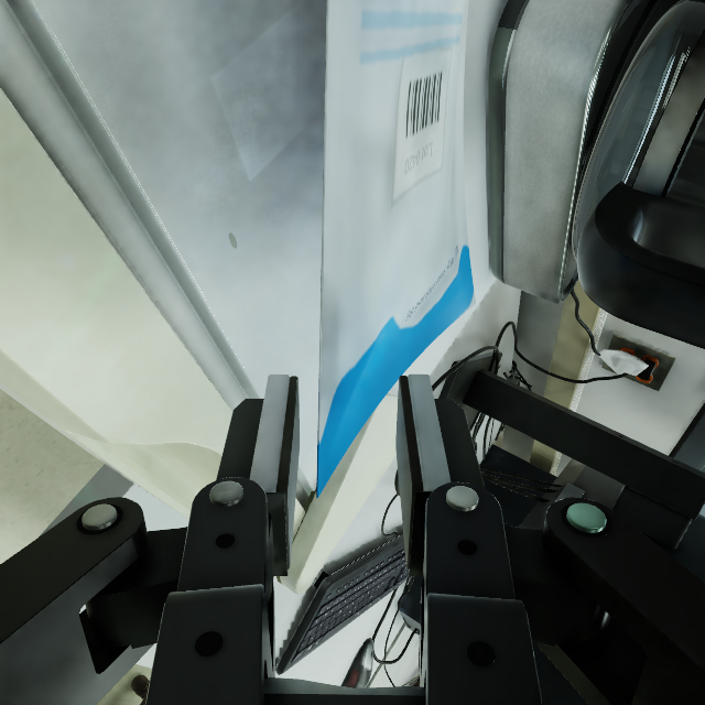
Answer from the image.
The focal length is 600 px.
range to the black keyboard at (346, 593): 83.8 cm.
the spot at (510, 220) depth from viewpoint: 34.0 cm.
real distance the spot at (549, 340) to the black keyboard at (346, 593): 64.2 cm.
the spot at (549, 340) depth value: 119.1 cm.
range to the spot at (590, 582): 8.5 cm.
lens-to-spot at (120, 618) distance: 9.2 cm.
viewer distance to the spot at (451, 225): 21.4 cm.
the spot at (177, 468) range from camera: 24.7 cm.
